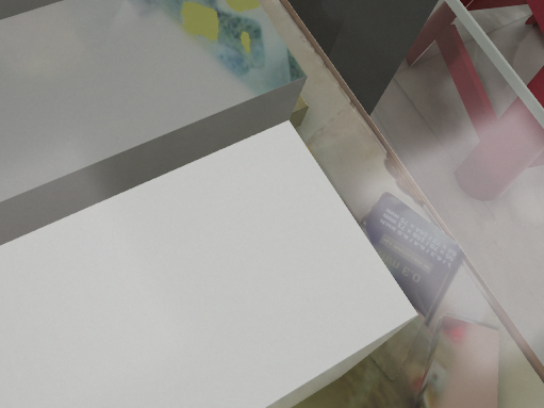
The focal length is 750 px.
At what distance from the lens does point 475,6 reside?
4.936 ft

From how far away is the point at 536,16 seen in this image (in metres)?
1.21

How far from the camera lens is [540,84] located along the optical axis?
122.2 cm

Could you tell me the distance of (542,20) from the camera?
3.933 ft

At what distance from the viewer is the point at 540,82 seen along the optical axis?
4.007 ft

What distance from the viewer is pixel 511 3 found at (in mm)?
1534

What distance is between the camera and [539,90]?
4.024ft
